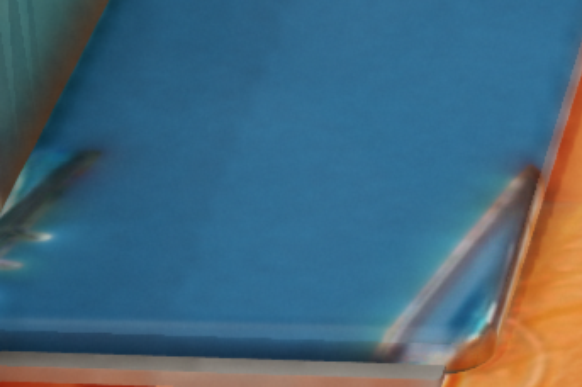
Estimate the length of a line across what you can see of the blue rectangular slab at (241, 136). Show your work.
True span ~ 8.0 cm
Opposite edges: (40, 132), (559, 144)
Span in the image = sqrt((559 - 40)**2 + (144 - 132)**2) = 519 px
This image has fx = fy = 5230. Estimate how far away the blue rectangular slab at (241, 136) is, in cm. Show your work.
Depth = focal length * true span / span in the image = 5230 * 8.0 / 519 = 80.6 cm
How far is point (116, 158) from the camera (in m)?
0.80
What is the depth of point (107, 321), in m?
0.75
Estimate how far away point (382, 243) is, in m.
0.77
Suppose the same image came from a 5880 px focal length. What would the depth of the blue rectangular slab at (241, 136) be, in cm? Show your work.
Depth = focal length * true span / span in the image = 5880 * 8.0 / 519 = 90.6 cm
